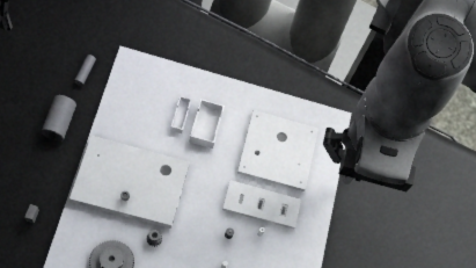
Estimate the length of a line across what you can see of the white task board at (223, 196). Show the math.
True size ≈ 38.2 cm
Edges: (80, 161), (329, 223)
Size in the image = √((329 − 80)² + (223 − 161)²) = 257 px
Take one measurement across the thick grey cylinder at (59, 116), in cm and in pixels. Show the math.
True size ≈ 6.7 cm
Edges: (51, 139), (67, 96)
Size in the image = √((67 − 51)² + (139 − 96)²) = 46 px
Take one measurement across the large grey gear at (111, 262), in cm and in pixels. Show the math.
True size ≈ 6.2 cm
Edges: (89, 262), (134, 262)
Size in the image = 134 − 89 = 45 px
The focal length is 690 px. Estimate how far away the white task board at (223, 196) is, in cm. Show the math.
Depth = focal length × true size / size in the image = 690 × 38.2 / 257 = 102.6 cm
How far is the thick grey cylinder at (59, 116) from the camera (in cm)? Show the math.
Depth = focal length × true size / size in the image = 690 × 6.7 / 46 = 100.5 cm
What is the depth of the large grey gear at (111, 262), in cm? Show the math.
Depth = focal length × true size / size in the image = 690 × 6.2 / 45 = 95.1 cm
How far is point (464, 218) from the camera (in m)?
1.13
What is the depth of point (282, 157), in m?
1.08
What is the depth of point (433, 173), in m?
1.14
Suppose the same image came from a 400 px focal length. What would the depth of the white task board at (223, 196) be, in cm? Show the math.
Depth = focal length × true size / size in the image = 400 × 38.2 / 257 = 59.5 cm
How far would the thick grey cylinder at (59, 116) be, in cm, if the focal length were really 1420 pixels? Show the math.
Depth = focal length × true size / size in the image = 1420 × 6.7 / 46 = 206.8 cm
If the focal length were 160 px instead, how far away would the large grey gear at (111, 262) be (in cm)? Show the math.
Depth = focal length × true size / size in the image = 160 × 6.2 / 45 = 22.0 cm
